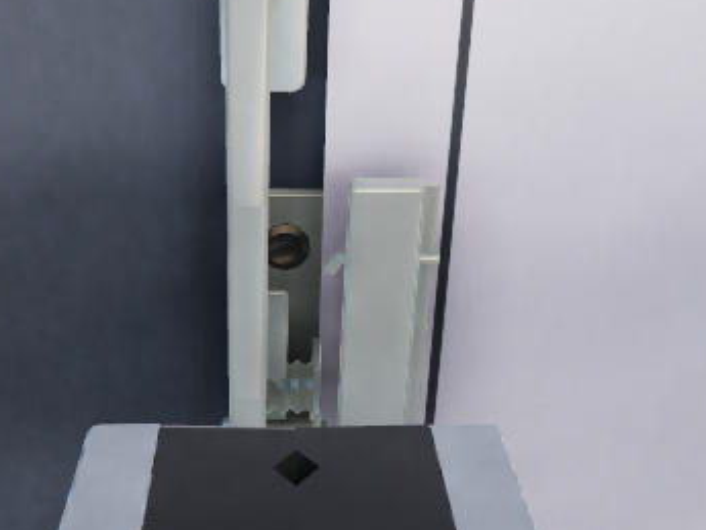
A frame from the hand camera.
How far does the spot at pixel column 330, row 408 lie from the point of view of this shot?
17.3 centimeters
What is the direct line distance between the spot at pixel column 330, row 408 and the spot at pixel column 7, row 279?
5.2 centimeters
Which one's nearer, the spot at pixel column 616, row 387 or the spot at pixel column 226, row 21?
the spot at pixel column 226, row 21
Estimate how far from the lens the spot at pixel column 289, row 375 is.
16.4 centimeters
